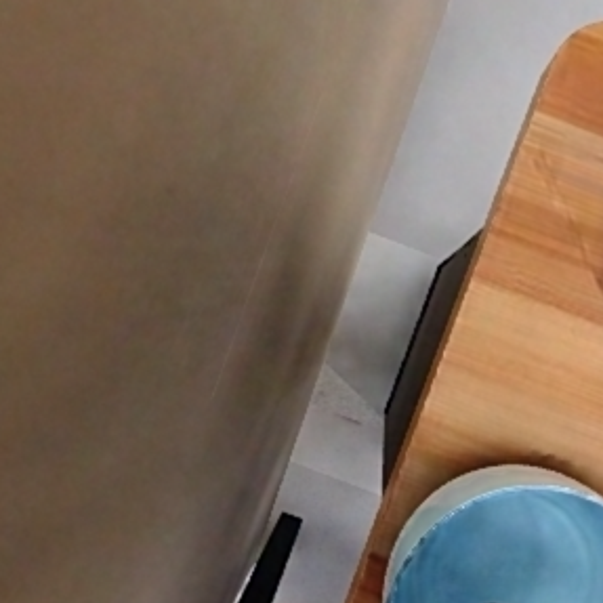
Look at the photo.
- Quick one: depth of the spot at pixel (196, 72)?
- The depth is 4 inches.
- Can you see whether the spot at pixel (330, 45) or the spot at pixel (87, 198) is farther from the camera?
- The spot at pixel (330, 45), I'd say.
- I need to know which is nearer the camera, the spot at pixel (234, 74) or the spot at pixel (238, 204).
- It looks like the spot at pixel (234, 74) is nearer.
- How far is the spot at pixel (595, 421) from where the picture was taken?
- About 4 inches from the camera.
- depth of the spot at pixel (545, 240)
- Approximately 5 inches.
